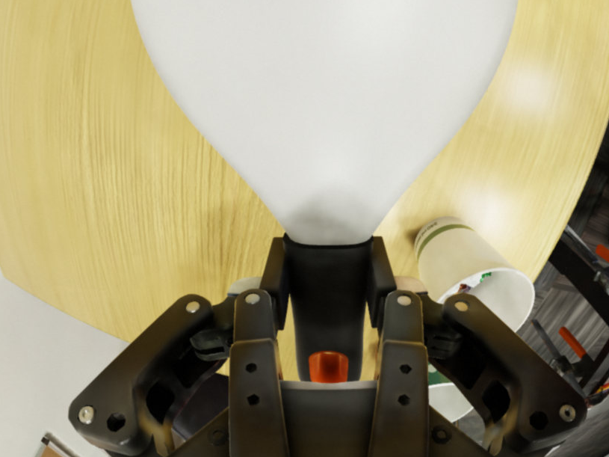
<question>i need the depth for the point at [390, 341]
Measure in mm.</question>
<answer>Approx. 72 mm</answer>
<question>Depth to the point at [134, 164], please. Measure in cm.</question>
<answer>Approx. 27.6 cm</answer>
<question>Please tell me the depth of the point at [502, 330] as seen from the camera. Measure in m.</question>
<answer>Approx. 0.072 m</answer>
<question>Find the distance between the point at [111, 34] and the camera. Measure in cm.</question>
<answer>Approx. 21.3 cm</answer>
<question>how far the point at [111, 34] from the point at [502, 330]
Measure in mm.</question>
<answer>Approx. 360 mm</answer>
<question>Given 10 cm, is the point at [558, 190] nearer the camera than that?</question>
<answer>Nope</answer>
